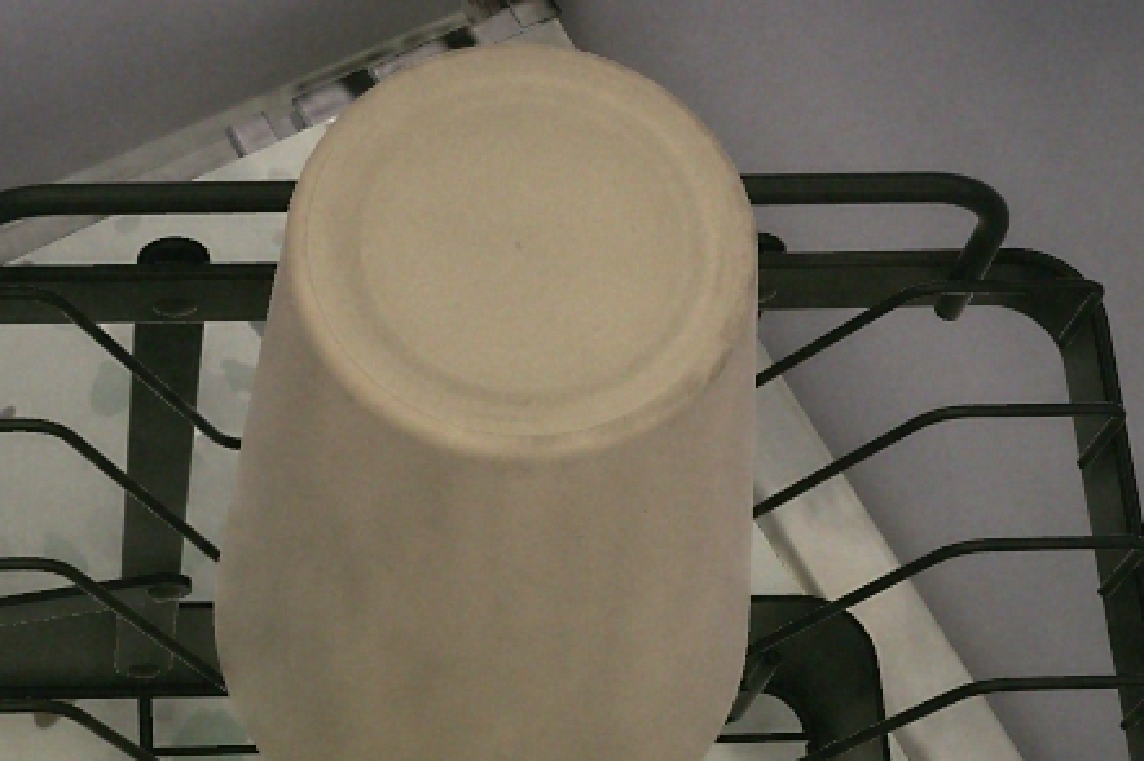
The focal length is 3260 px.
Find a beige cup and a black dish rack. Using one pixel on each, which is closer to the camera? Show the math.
Beige cup: at (480, 550), depth ≈ 42.7 cm
Black dish rack: at (76, 648), depth ≈ 69.6 cm
Comparison: 42.7 < 69.6
Closer to the camera: beige cup
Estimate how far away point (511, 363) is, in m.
0.411
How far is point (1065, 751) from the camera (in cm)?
76.8
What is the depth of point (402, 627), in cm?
45.2
